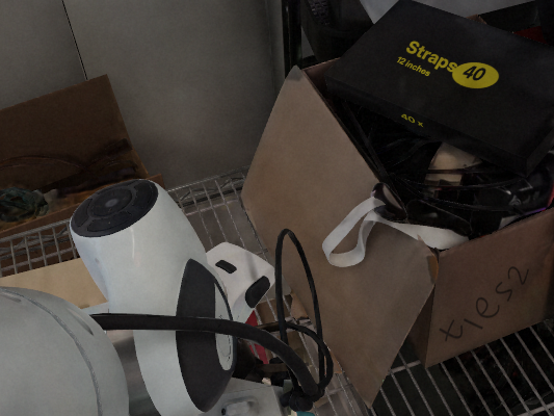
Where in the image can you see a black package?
(458, 80)

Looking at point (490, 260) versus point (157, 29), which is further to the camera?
point (157, 29)

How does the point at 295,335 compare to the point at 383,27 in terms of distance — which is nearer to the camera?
the point at 383,27

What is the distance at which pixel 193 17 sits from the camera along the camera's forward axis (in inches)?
68.28

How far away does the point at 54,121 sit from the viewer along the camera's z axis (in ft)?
5.767

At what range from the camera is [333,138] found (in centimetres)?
95.6

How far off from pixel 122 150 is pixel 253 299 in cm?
112.0

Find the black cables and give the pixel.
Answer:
[372, 133]

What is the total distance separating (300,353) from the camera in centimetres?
130.3

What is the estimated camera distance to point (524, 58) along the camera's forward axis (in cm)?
90.3

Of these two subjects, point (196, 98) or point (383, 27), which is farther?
point (196, 98)

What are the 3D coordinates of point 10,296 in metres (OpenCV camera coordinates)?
(-0.108, 0.036, 0.331)

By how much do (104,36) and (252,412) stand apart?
47.44 inches

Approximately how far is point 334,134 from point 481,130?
0.177 m

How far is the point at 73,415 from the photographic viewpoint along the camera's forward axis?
310mm

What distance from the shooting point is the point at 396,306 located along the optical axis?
33.92 inches

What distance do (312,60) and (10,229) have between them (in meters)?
0.720

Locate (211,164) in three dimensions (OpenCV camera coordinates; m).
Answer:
(-0.163, -0.108, 2.050)

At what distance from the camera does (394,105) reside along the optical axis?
35.81 inches
